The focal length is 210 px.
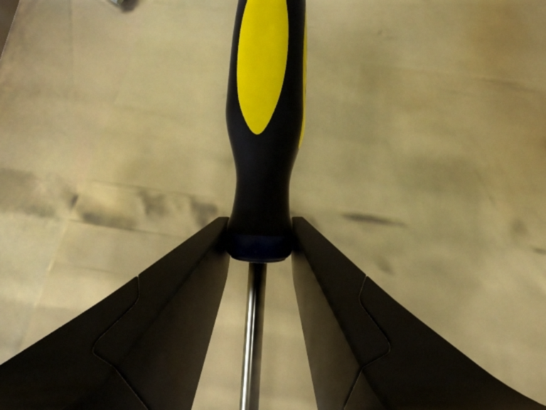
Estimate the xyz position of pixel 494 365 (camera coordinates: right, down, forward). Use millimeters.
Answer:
(110, 80, 104)

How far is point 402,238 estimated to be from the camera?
0.366 feet

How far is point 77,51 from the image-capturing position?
128mm

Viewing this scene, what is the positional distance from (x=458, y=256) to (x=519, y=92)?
0.10 meters

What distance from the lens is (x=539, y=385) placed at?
10.2 cm

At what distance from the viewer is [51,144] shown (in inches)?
4.79

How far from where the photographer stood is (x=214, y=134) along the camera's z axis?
12.1 centimetres

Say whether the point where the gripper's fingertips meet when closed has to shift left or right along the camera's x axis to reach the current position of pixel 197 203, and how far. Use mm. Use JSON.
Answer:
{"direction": "left", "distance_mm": 35}

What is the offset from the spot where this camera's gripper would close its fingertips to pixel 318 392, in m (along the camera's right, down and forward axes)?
(0.017, 0.033, -0.031)

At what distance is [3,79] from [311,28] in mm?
190

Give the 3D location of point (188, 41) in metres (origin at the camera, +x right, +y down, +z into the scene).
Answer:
(-0.052, -0.100, 0.128)

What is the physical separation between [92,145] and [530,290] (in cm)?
25.1

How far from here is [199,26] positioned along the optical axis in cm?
12.9

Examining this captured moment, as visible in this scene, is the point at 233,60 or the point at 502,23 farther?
the point at 502,23

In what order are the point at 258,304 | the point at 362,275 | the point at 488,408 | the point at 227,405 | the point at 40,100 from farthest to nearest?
1. the point at 40,100
2. the point at 227,405
3. the point at 258,304
4. the point at 362,275
5. the point at 488,408

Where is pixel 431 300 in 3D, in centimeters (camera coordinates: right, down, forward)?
(8.2, 4.9, 10.8)

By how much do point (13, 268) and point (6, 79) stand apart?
0.11 meters

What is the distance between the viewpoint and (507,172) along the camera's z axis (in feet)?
0.38

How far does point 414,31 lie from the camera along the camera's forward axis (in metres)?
0.13

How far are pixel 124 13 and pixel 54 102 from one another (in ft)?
0.23

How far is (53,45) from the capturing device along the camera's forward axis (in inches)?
5.09

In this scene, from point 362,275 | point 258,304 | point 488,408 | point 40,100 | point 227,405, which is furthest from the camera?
point 40,100

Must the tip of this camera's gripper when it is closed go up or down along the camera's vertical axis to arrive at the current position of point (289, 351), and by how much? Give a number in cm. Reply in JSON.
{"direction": "down", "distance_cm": 6.6}

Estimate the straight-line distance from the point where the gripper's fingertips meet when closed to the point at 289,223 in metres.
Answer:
0.02

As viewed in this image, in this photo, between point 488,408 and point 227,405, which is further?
point 227,405

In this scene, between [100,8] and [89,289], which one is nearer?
[89,289]

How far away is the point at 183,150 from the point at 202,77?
0.05 meters
